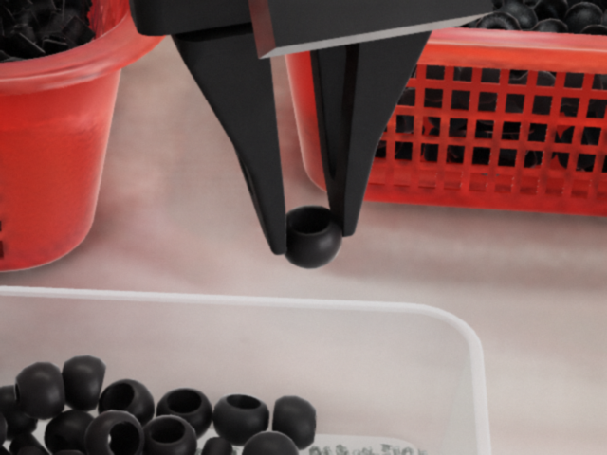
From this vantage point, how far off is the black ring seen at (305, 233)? about 16.9 in
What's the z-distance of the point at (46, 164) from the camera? about 20.9 in
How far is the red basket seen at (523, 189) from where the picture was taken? about 24.2 in
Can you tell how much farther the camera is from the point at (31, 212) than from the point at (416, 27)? about 9.5 in
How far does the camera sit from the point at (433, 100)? about 22.5 in
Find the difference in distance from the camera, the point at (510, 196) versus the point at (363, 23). about 12.0 in
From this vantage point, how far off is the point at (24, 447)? about 18.4 in
